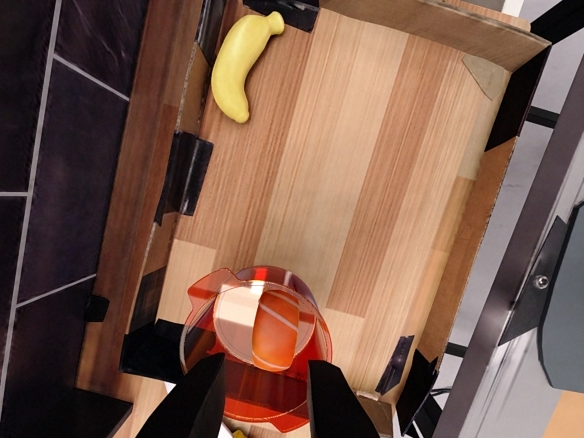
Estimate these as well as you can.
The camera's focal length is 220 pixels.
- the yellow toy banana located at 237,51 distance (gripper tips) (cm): 17.0
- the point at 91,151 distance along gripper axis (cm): 4.5
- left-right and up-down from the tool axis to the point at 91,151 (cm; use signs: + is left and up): (11.0, 10.7)
